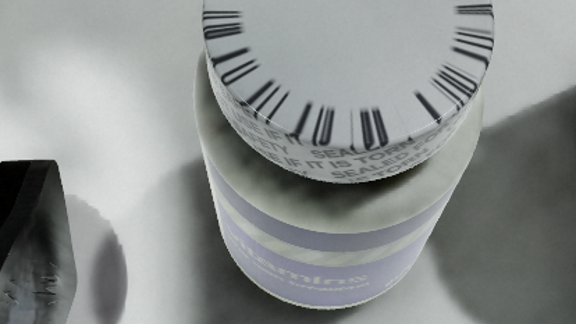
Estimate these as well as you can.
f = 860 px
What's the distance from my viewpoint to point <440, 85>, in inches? Seen from the camera, point <440, 85> lies at a depth of 4.4 inches.
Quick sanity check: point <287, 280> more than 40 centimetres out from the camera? No
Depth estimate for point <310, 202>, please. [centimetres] In camera coordinates, point <310, 202> has a depth of 12.6 centimetres.
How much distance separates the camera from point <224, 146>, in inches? Measured from the camera, point <224, 146> is 5.1 inches away.
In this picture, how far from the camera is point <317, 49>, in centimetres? The distance between the lens and point <317, 49> is 11.4 centimetres.
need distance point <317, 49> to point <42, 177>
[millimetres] The actual distance between point <317, 49> and point <42, 177> is close to 39 millimetres.
